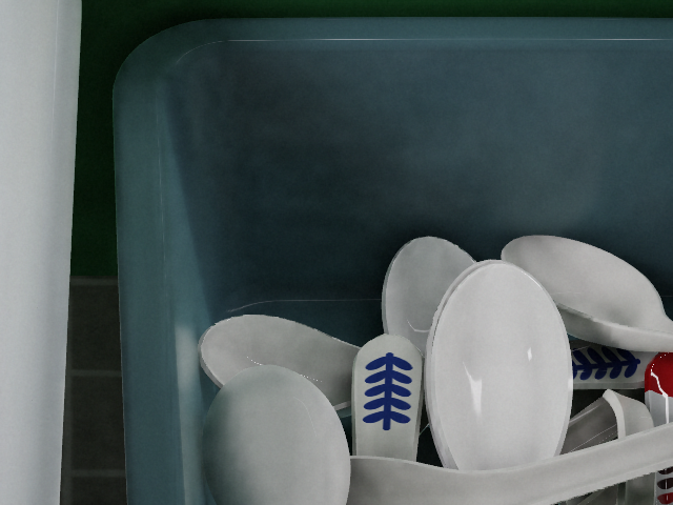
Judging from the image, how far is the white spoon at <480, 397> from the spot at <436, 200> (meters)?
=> They're about 0.086 meters apart.
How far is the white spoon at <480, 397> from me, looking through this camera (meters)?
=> Approximately 0.676 meters.
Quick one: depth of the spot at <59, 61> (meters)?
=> Close to 0.608 meters.
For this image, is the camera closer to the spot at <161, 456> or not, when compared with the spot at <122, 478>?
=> yes
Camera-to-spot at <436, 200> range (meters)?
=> Estimated at 0.740 meters.
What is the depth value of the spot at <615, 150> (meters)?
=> The depth is 0.736 meters.
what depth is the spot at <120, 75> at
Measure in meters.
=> Somewhere near 0.688 meters.
